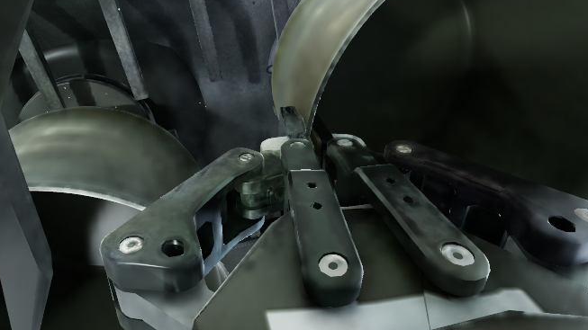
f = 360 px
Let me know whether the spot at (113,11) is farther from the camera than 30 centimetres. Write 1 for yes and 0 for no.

0

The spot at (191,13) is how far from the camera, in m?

About 0.282 metres

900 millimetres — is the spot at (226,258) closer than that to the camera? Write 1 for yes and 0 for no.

1

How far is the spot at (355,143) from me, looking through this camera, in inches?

About 5.1 inches

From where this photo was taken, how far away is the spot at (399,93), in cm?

About 27.1 centimetres

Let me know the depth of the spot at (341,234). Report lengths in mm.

About 82 millimetres

